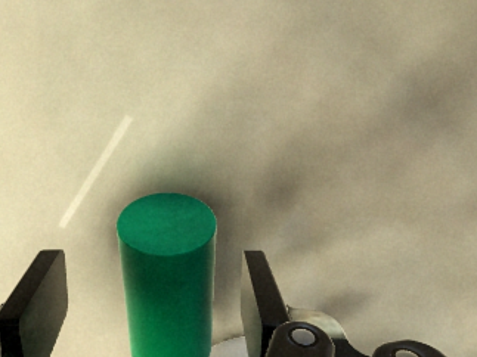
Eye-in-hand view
Q: At what distance from the camera does the spot at <396, 179> appear, in inches?
A: around 5.6 inches
Q: Up-down offset from the TCP line to the spot at <396, 179>, per the wrist camera, in inches?
A: up 1.1 inches
Q: Along the gripper frame's vertical axis, how far is the spot at <170, 142> from where the gripper points, in inches?
A: up 1.6 inches
Q: How much further along its pointing direction must the tool tip go to reach the level of the spot at <170, 142>, in inches?
A: around 0.4 inches
Q: Right or left: which way to slide the gripper toward the spot at <396, 179>?
A: right
